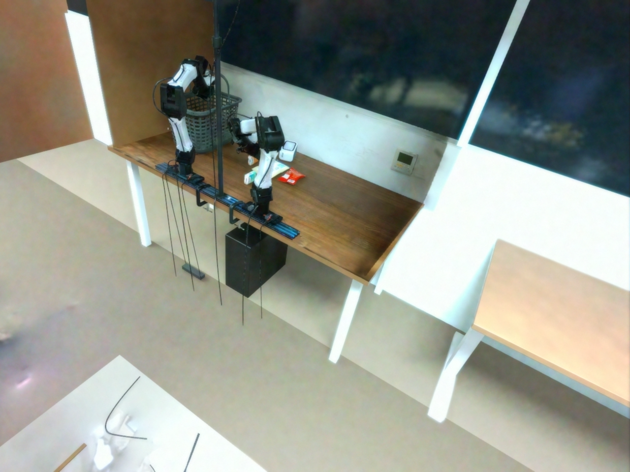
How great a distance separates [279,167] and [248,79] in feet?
2.275

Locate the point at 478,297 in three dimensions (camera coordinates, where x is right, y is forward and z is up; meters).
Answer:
(0.980, 2.102, -0.368)

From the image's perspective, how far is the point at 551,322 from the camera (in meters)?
1.401

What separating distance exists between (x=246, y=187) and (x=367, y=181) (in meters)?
0.741

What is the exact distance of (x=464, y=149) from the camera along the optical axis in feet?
5.789

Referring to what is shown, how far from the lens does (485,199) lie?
5.980ft

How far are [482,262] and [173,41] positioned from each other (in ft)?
7.157

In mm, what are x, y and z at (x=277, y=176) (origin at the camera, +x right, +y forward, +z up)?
(-213, 2008, 340)

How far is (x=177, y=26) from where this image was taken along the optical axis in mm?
2000

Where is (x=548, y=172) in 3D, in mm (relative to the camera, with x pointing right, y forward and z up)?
(1094, 1642, 297)

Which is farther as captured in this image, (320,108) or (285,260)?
(285,260)

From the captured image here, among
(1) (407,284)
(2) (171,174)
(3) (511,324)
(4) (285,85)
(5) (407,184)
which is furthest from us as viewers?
(1) (407,284)

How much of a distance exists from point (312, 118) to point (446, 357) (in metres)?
1.652

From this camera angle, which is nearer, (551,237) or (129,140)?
(551,237)

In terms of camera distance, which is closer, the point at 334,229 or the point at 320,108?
the point at 334,229

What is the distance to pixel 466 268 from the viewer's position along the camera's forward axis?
2058 millimetres

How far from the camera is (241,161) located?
208.9cm

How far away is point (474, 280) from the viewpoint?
206.5 centimetres

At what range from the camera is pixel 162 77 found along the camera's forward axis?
206.6 centimetres

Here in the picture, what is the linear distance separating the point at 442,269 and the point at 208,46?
204.6 cm

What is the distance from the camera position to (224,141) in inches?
86.22

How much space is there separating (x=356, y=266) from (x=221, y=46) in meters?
0.999

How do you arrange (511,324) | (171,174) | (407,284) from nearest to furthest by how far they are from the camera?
1. (511,324)
2. (171,174)
3. (407,284)
